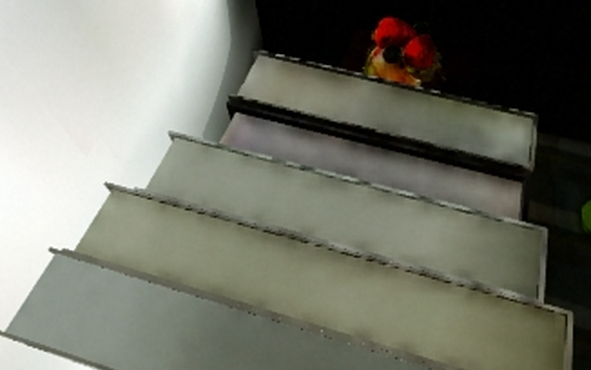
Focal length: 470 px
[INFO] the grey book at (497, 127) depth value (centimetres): 22.9
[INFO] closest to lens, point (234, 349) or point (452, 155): point (234, 349)
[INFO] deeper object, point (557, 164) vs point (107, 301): point (557, 164)
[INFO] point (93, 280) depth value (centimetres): 18.2
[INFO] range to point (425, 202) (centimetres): 18.7
